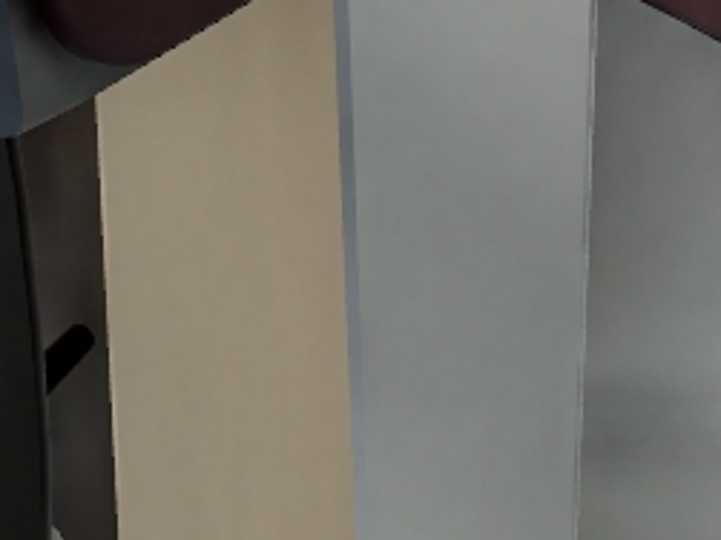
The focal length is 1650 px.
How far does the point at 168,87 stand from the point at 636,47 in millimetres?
54

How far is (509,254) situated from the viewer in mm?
125

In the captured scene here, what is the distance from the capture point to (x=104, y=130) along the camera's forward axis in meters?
0.19

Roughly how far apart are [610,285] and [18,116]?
98 mm

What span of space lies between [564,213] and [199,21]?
0.100 feet

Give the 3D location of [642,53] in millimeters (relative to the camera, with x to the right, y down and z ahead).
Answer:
(30, -23, 177)

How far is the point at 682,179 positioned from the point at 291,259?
0.158 ft

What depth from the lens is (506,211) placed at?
0.12 metres

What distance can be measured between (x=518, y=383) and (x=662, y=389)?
0.07 metres

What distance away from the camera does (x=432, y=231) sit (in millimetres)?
125

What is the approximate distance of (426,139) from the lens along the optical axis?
0.399ft

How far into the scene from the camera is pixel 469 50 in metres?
0.12

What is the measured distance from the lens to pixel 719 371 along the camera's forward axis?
194mm

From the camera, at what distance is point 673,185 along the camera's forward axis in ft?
0.60

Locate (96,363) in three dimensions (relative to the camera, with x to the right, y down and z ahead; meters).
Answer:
(-0.173, 0.061, 1.078)

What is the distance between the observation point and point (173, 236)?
200 mm

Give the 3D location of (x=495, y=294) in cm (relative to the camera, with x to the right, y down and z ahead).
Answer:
(1.0, 0.2, 12.7)

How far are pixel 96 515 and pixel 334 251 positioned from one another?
37.93 inches
